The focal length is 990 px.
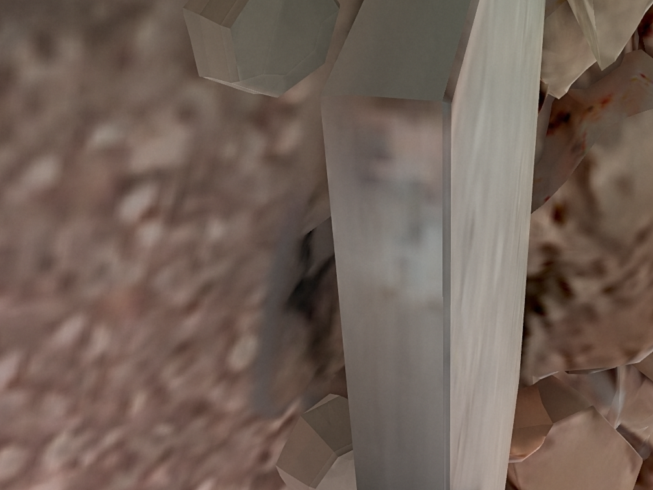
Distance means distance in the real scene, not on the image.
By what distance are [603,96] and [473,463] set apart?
11.8 centimetres

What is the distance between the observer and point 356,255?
6.0 cm

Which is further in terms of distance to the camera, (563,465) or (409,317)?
(563,465)

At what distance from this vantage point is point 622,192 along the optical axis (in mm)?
184

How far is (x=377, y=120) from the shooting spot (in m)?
0.053

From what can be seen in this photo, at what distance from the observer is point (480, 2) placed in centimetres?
6.1

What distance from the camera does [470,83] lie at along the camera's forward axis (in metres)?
0.060

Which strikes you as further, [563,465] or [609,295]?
[563,465]

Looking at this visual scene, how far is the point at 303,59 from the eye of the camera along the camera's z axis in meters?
0.128

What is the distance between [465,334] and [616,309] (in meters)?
0.132

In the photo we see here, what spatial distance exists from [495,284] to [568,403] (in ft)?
0.535

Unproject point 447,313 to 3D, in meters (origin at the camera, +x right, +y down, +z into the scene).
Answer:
(0.008, 0.004, 0.061)

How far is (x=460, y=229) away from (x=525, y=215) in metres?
0.096

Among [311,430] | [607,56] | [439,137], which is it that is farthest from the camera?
[311,430]

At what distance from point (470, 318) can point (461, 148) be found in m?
0.020

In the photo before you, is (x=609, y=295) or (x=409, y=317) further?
(x=609, y=295)

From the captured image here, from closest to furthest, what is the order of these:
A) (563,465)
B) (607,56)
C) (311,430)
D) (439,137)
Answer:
(439,137) < (607,56) < (311,430) < (563,465)

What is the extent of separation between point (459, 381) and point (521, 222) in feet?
0.249

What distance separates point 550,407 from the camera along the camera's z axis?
248 millimetres

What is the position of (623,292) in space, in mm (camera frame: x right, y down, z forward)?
(58, 9, 192)

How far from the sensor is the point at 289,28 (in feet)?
0.407

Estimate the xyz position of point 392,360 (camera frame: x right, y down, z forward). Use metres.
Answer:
(0.004, 0.008, 0.065)

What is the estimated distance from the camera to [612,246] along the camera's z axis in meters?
0.186
